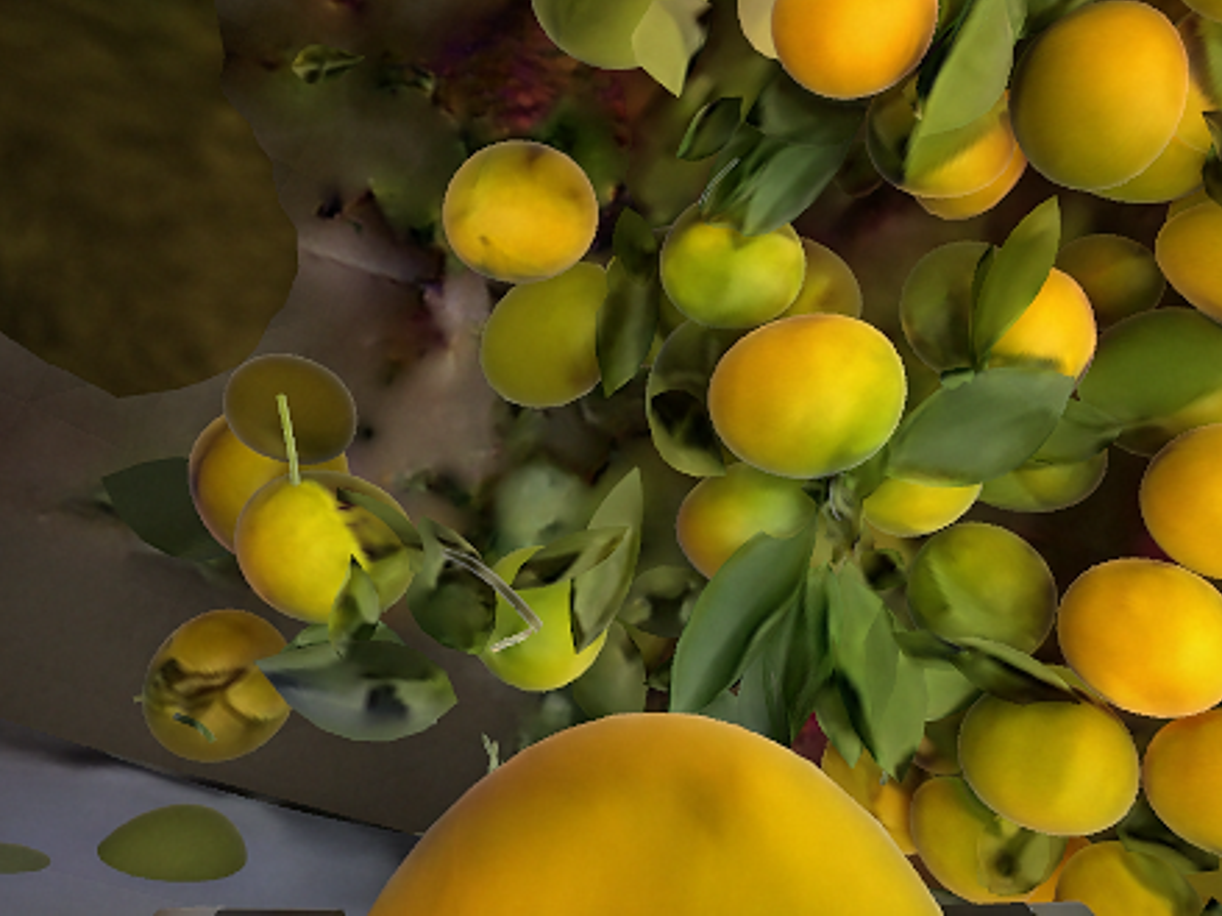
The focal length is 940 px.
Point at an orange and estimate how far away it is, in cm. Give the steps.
Position in the image: (1123, 605)
Endpoints: (1151, 559), (1151, 714)
Apparent span = 714 - 559 = 155 px
Actual span ~ 5.0 cm
Distance from the camera = focal length * actual span / apparent span = 940 * 5.0 / 155 = 30.3 cm
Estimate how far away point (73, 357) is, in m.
0.42
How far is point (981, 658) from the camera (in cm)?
32.7
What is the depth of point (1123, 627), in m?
0.30
